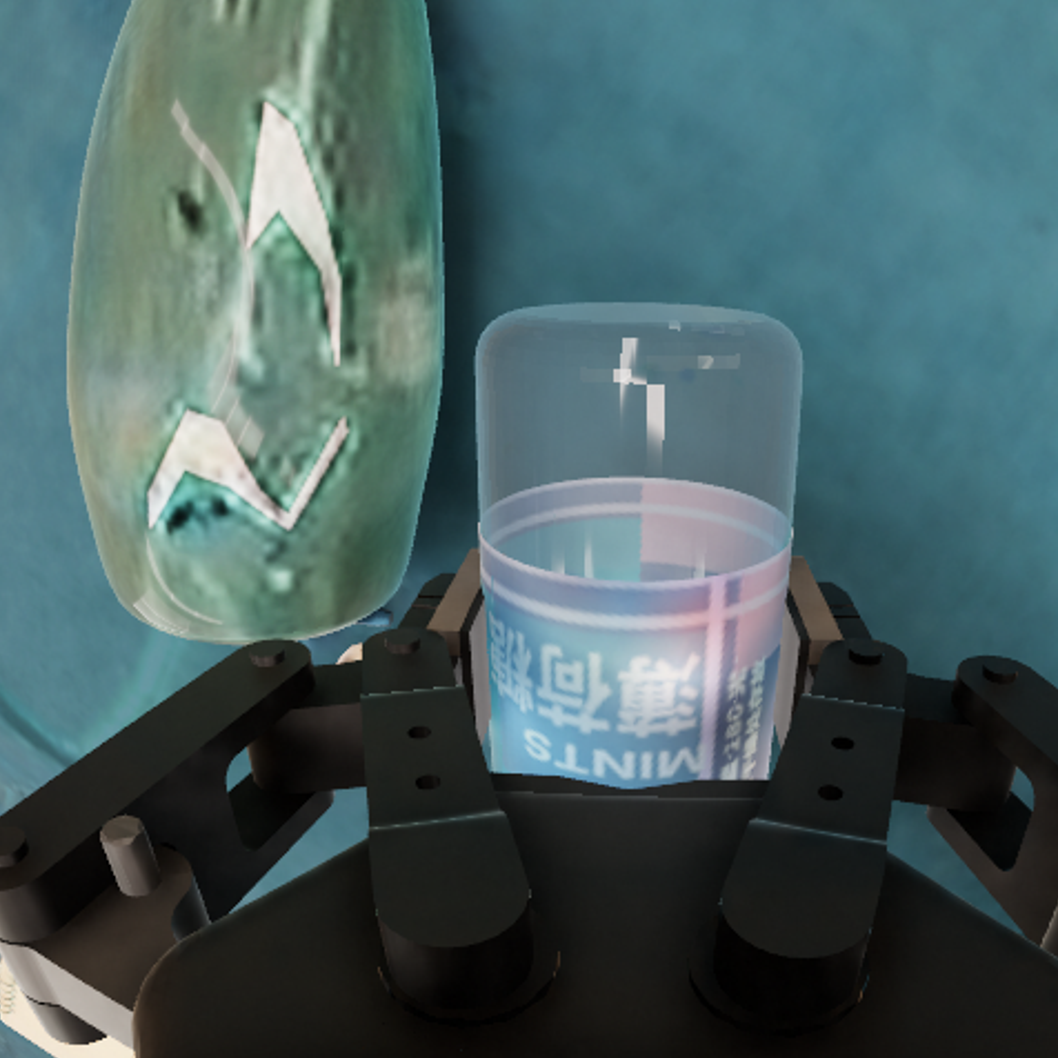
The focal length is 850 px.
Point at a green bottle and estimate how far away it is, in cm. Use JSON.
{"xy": [294, 374], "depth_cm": 15.3}
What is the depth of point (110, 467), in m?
0.15
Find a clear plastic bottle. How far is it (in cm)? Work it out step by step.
Location: (585, 632)
Edges: (480, 545), (791, 545)
Size in pixels = 791 - 480 = 311 px
Actual size ≈ 4.7 cm
Depth = focal length · actual size / size in pixels = 850 · 4.7 / 311 = 12.8 cm
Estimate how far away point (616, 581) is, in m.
0.11
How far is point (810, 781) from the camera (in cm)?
7.7
